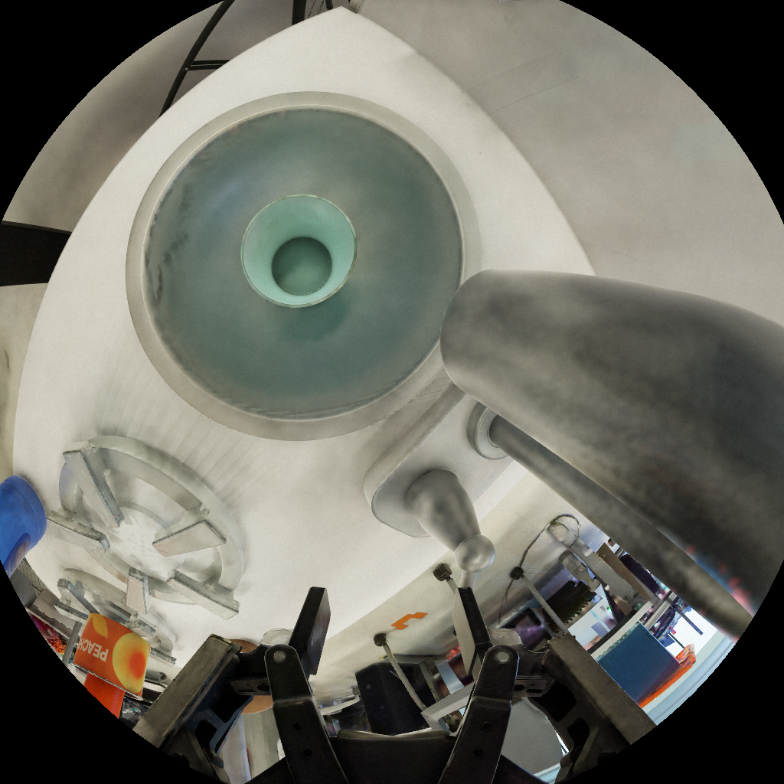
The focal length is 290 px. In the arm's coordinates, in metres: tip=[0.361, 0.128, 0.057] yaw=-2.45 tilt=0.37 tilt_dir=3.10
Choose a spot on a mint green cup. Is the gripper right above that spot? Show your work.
Mint green cup: pixel (314, 262)
Where the gripper would land: (366, 527)
Gap right in the picture ~ -0.016 m
Gap up in the picture ~ 0.148 m
Picture right, in the arm's axes = (cos(yaw), sin(yaw)) = (cos(-2.45), sin(-2.45)) = (-0.770, -0.638)
Picture up, in the arm's axes = (-sin(yaw), cos(yaw)) = (0.638, -0.770)
Move = gap right * picture right + gap up * picture up = -0.016 * (-0.770, -0.638) + 0.148 * (0.638, -0.770) = (0.107, -0.104) m
Goal = tip + move = (0.361, 0.128) + (0.107, -0.104) = (0.468, 0.024) m
Distance to move = sqrt(0.107**2 + (-0.104)**2) = 0.149 m
Lined up (within 0.02 m)? 0.149 >= 0.02, so no
